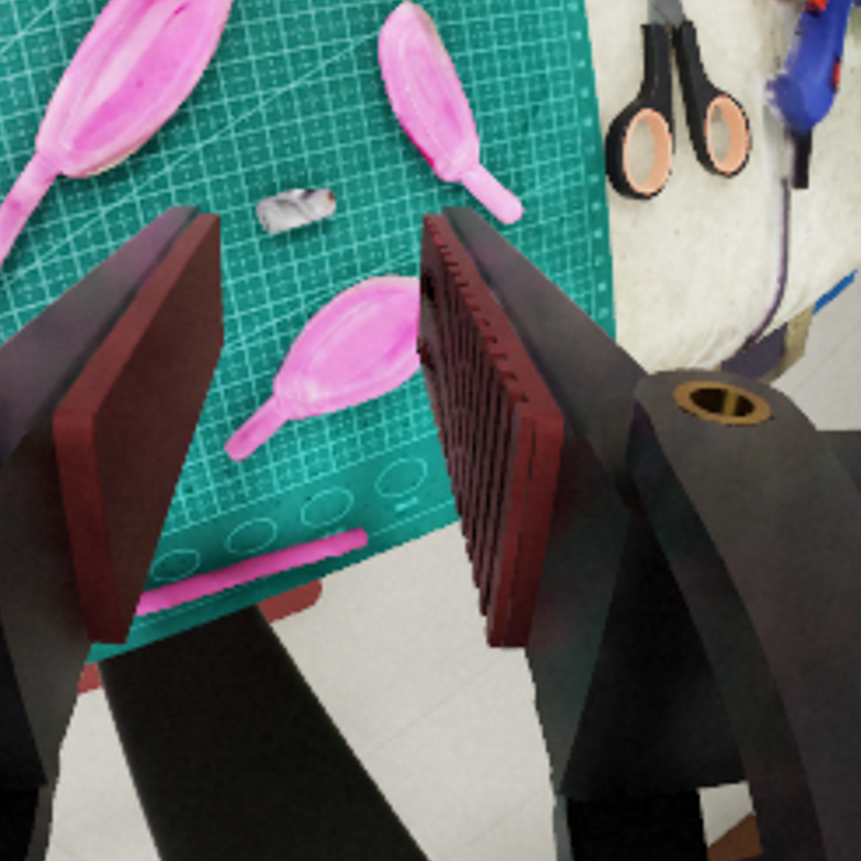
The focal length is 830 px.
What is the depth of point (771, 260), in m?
0.33
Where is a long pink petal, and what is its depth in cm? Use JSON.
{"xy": [173, 33], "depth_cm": 20.2}
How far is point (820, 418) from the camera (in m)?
1.65
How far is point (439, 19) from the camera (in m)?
0.24
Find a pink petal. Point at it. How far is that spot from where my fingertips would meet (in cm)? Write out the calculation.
Where the fingertips would meet: pixel (320, 285), depth ≈ 12.2 cm
Pink petal: pixel (372, 316), depth ≈ 25.0 cm
Forward = object depth - fingertip depth = 25.0 - 12.2 = 12.8 cm
Right of the fingertips ≈ 1.7 cm
Down from the fingertips ≈ -0.2 cm
Total distance = √(forward² + right² + down²) = √(12.8² + 1.7² + (-0.2)²) = 12.9 cm
